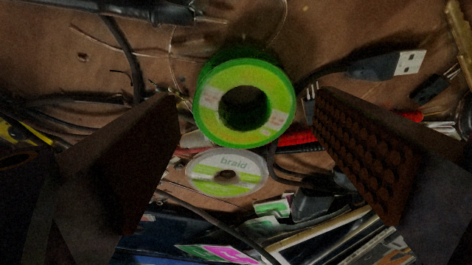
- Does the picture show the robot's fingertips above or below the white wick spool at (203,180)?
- Above.
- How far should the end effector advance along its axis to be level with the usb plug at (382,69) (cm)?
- 1.3 cm.
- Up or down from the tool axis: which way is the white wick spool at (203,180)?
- Down.
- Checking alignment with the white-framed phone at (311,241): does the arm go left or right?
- Right.
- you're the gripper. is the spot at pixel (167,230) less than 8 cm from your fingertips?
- No.
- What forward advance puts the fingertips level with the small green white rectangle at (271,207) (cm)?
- 4.0 cm.
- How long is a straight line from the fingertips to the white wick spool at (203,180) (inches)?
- 2.7 in.
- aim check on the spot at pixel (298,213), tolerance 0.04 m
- No.
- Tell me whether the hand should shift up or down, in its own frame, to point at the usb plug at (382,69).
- Up.
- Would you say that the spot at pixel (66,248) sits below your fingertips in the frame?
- Yes.
